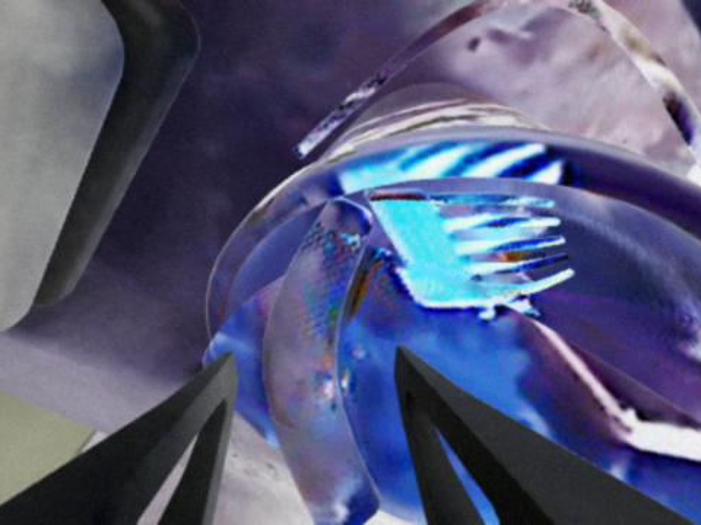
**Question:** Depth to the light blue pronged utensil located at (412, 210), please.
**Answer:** 4.9 in

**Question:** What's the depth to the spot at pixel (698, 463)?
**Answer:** 4.8 in

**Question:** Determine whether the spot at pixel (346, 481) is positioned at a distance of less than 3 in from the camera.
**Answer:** Nope

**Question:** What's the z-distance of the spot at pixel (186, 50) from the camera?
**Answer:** 9.6 in

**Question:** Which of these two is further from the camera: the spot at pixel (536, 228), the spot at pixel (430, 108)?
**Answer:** The spot at pixel (536, 228)

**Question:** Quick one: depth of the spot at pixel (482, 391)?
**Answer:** 5.4 in

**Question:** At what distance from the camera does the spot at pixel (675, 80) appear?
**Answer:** 4.8 in

